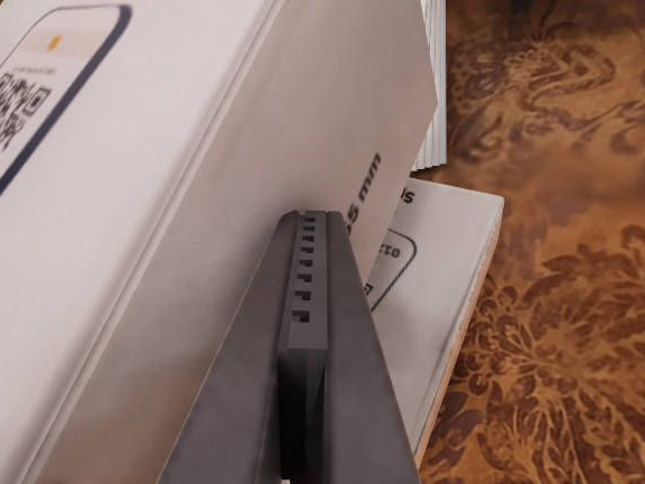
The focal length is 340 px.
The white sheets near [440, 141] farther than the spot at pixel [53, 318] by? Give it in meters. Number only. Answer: 0.183
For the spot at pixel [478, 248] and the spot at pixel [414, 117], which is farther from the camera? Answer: spot at pixel [478, 248]
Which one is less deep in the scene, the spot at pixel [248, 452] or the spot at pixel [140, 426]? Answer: spot at pixel [248, 452]
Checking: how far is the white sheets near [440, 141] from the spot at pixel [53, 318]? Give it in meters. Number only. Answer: 0.230
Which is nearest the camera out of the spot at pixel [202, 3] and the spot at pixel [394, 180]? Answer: spot at pixel [202, 3]
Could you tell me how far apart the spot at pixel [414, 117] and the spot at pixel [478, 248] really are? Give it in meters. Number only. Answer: 0.067
